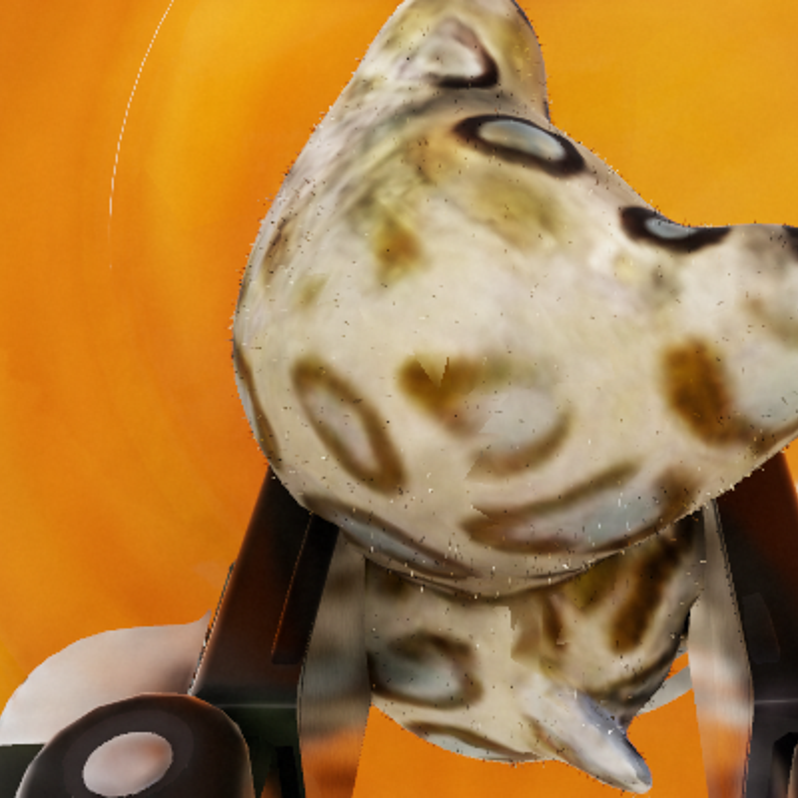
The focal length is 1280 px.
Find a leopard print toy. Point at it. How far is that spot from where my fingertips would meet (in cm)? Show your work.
Where the fingertips would meet: at (533, 492), depth ≈ 11.3 cm
Leopard print toy: at (499, 453), depth ≈ 7.8 cm
Ahead = object depth - fingertip depth = 7.8 - 11.3 = -3.5 cm
Right of the fingertips ≈ -0.2 cm
Down from the fingertips ≈ -0.5 cm
Distance = √(ahead² + right² + down²) = √((-3.5)² + (-0.2)² + (-0.5)²) = 3.5 cm
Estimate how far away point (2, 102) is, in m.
0.12
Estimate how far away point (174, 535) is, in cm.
16.2
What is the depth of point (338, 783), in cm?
9.1
